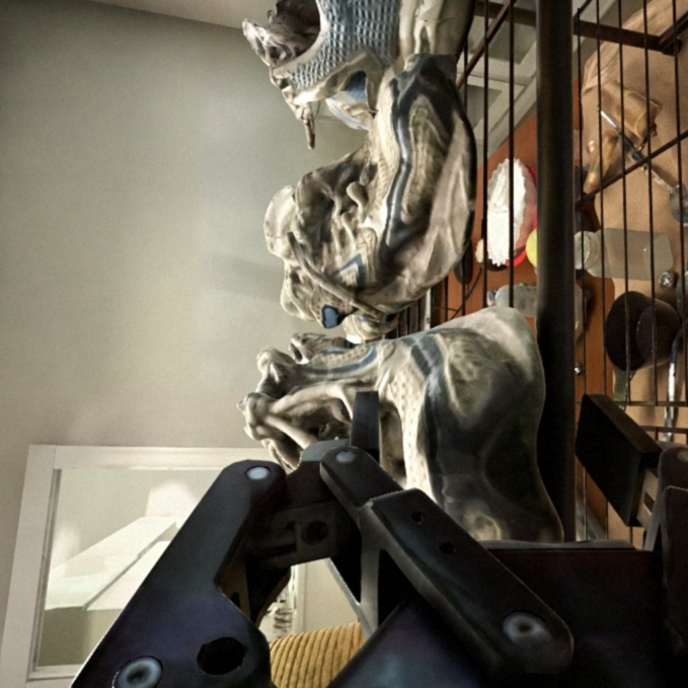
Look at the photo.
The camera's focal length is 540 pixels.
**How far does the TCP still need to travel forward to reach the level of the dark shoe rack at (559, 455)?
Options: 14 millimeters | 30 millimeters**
14 millimeters

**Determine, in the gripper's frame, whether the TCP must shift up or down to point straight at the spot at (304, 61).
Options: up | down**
up

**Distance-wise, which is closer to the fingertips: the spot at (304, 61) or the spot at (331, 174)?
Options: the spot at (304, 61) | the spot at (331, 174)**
the spot at (331, 174)

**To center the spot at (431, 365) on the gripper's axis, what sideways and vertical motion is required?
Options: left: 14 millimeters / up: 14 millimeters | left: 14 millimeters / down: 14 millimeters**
left: 14 millimeters / up: 14 millimeters

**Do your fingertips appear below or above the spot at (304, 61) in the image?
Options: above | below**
below

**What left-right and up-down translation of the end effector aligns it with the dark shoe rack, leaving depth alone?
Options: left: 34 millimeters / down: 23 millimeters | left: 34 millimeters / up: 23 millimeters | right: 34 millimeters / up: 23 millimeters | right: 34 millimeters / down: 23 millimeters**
right: 34 millimeters / down: 23 millimeters

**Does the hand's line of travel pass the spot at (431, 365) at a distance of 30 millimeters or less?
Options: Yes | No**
Yes

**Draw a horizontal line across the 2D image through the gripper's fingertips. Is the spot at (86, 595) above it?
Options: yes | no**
no

